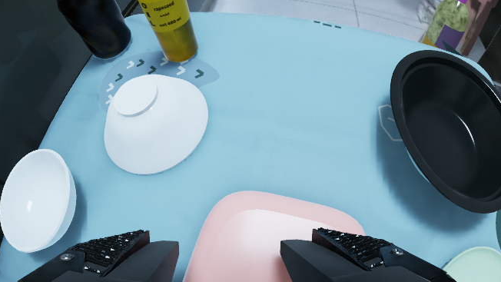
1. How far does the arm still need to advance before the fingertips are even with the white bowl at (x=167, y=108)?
6.9 cm
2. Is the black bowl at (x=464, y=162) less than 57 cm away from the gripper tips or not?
Yes
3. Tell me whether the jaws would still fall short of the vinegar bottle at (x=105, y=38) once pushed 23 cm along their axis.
No
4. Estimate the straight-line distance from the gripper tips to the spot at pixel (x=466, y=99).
27.3 cm
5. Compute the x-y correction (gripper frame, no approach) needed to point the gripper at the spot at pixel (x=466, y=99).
Right by 25.0 cm; up by 10.2 cm
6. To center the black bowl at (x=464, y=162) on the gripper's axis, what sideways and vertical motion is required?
Right by 23.0 cm; up by 3.8 cm
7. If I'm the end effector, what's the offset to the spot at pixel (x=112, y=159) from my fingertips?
Left by 10.7 cm; up by 4.4 cm; forward by 9.5 cm
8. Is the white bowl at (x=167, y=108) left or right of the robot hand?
Left
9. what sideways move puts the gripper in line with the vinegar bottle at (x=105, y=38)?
Left by 14.3 cm
